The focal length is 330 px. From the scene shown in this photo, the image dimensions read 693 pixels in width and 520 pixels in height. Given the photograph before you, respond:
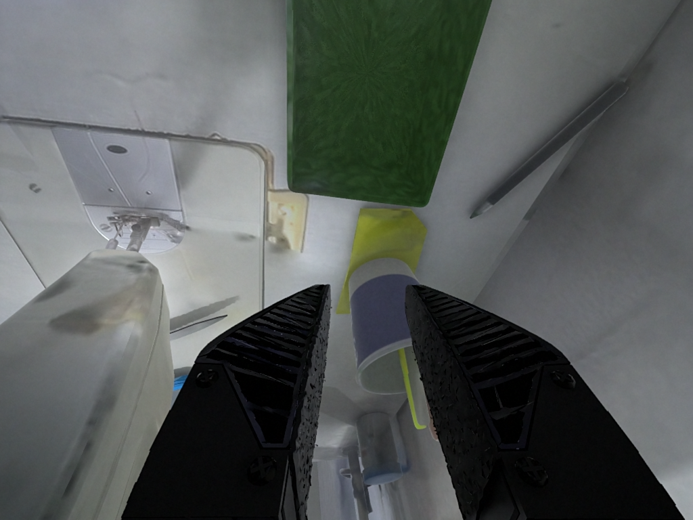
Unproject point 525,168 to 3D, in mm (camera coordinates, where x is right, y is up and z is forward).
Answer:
(137, 70, 250)

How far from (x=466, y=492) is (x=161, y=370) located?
16.4cm

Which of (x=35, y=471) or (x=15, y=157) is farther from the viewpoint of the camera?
(x=15, y=157)

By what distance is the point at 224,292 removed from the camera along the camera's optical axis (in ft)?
1.005

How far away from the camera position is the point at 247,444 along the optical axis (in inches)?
2.23

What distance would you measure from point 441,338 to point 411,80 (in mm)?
176

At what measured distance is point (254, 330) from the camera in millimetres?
85

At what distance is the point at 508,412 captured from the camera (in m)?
0.062

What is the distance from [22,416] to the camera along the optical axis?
107 mm

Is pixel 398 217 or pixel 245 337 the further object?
pixel 398 217

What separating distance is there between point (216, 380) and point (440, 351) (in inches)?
2.09

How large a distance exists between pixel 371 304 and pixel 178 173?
167 millimetres

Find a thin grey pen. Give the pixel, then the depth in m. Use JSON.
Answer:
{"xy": [554, 142], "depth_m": 0.238}

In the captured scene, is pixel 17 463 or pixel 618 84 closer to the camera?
pixel 17 463

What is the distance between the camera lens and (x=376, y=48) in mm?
185

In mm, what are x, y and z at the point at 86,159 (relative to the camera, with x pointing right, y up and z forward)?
(-164, 63, 205)

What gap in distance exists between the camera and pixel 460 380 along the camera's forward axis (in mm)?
70

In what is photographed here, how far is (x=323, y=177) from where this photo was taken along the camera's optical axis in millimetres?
216

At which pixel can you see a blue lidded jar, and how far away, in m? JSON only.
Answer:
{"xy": [371, 449], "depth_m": 0.522}
